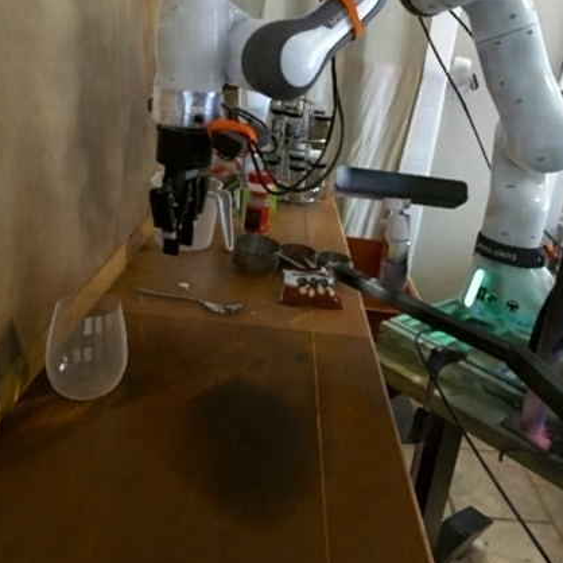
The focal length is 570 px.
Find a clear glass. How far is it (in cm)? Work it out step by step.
Pixel: (98, 318)
Edges: (86, 292), (86, 400)
Apparent size = 400 - 292 = 108 px
Physical size ≈ 11.0 cm
Depth = focal length · physical size / apparent size = 570 · 11.0 / 108 = 58.1 cm
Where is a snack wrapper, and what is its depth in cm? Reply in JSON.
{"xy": [313, 284], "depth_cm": 89.1}
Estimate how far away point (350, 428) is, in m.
0.597
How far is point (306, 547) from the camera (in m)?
0.446
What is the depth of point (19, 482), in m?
0.470
